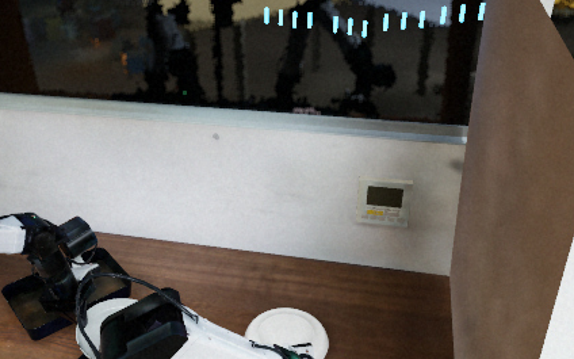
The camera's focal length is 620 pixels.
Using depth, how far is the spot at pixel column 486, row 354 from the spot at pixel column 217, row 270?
Approx. 80 centimetres

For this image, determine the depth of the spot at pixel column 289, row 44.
Approx. 136 centimetres

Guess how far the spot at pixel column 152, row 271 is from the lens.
Approx. 155 centimetres

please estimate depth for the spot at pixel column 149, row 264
Approx. 157 centimetres

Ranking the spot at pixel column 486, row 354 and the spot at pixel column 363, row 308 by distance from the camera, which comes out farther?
The spot at pixel column 363, row 308

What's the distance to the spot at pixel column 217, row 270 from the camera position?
Approx. 156 centimetres

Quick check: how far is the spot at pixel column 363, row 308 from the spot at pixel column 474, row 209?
Approx. 42 centimetres

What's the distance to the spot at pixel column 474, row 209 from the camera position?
Approx. 115 centimetres

